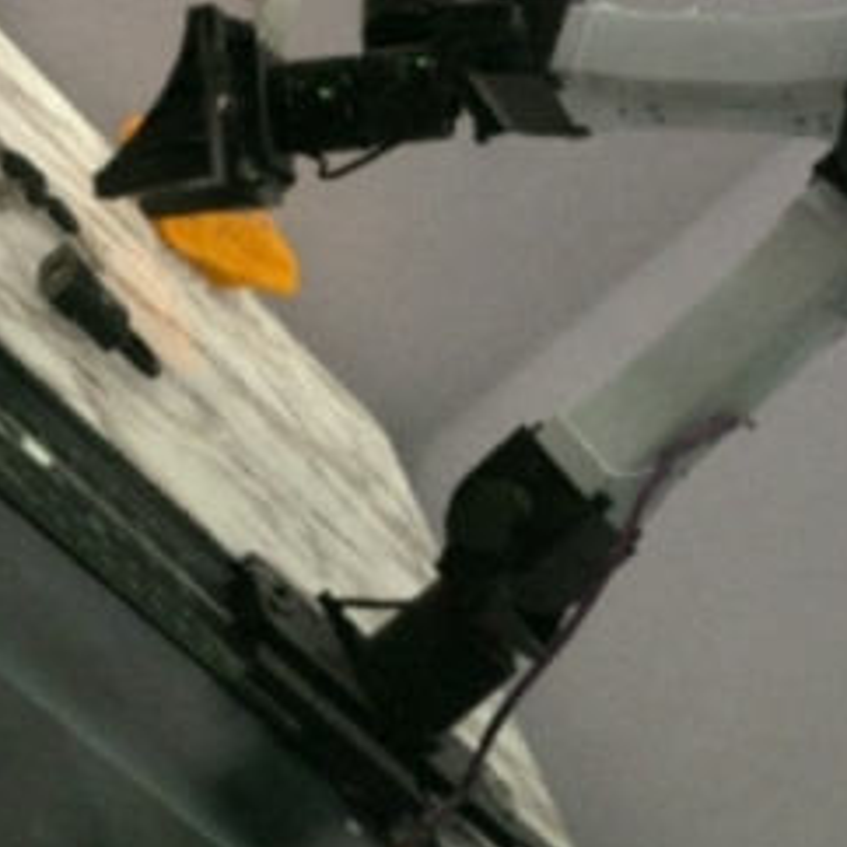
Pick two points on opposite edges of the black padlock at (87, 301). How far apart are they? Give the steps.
Physical size ≈ 9.1 cm
Opposite edges: (45, 259), (160, 374)
Size in pixels = sqrt((160 - 45)^2 + (374 - 259)^2) = 163 px
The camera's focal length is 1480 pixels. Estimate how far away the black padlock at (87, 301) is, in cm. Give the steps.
Depth = focal length * physical size / size in pixels = 1480 * 9.1 / 163 = 82.6 cm
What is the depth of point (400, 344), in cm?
154.8
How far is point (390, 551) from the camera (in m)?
1.14
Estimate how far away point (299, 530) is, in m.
0.94
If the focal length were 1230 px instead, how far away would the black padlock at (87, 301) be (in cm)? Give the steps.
Depth = focal length * physical size / size in pixels = 1230 * 9.1 / 163 = 68.7 cm
